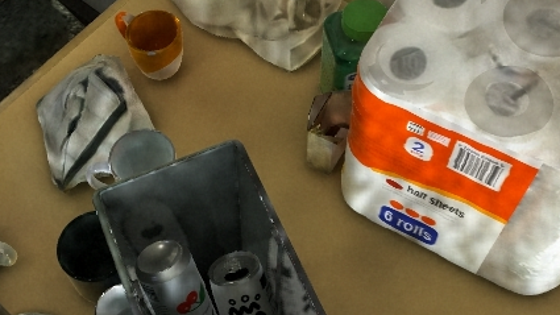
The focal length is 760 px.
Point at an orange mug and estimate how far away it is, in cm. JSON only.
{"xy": [157, 34], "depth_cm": 119.9}
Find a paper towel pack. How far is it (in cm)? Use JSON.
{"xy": [459, 168], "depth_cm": 83.3}
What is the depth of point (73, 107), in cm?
111.6
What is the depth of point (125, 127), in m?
1.127
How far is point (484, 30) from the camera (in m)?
0.830
